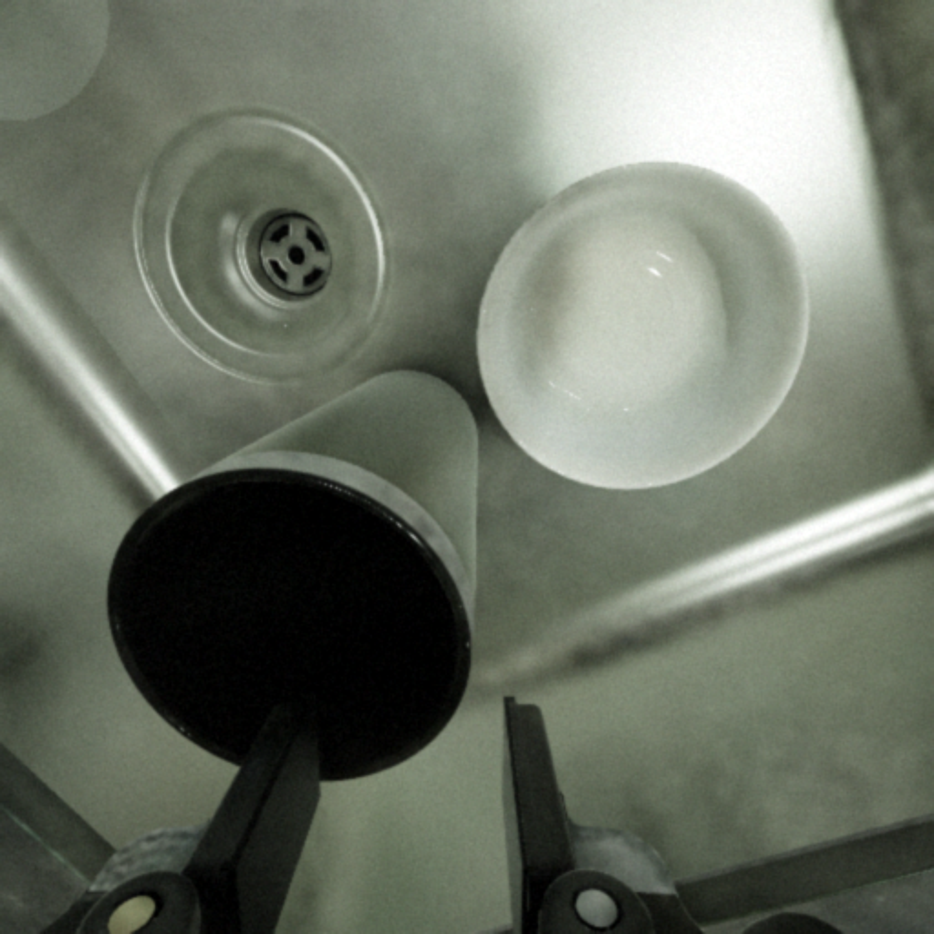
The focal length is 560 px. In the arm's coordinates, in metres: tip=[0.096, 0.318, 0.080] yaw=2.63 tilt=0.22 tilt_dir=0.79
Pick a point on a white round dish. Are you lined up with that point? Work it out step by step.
White round dish: pixel (692, 342)
Where the gripper would land: (466, 440)
Offset right in the image ≈ 0.100 m
Offset up in the image ≈ 0.048 m
Image right, in the arm's axes = (cos(yaw), sin(yaw)) = (cos(2.63), sin(2.63)) = (-0.872, 0.490)
Image up, in the arm's axes = (-sin(yaw), cos(yaw)) = (-0.490, -0.872)
Move = offset right · image right + offset up · image up = 0.100 · (-0.872, 0.490) + 0.048 · (-0.490, -0.872) = (-0.111, 0.007) m
Target = tip + move = (0.096, 0.318) + (-0.111, 0.007) = (-0.015, 0.325) m
Length of the move = √((-0.111)² + 0.007²) = 0.111 m
Lined up (within 0.02 m)? 0.111 ≥ 0.02, so no
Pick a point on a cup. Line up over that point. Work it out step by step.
Cup: pixel (336, 526)
Where the gripper would land: (466, 440)
Offset right in the image ≈ -0.053 m
Offset up in the image ≈ -0.025 m
Image right, in the arm's axes = (cos(yaw), sin(yaw)) = (cos(2.63), sin(2.63)) = (-0.872, 0.490)
Image up, in the arm's axes = (-sin(yaw), cos(yaw)) = (-0.490, -0.872)
Move = offset right · image right + offset up · image up = -0.053 · (-0.872, 0.490) + (-0.025) · (-0.490, -0.872) = (0.058, -0.004) m
Target = tip + move = (0.096, 0.318) + (0.058, -0.004) = (0.154, 0.314) m
Length of the move = √(0.058² + (-0.004)²) = 0.058 m
Lined up before the move (within 0.02 m)? 0.058 ≥ 0.02, so no
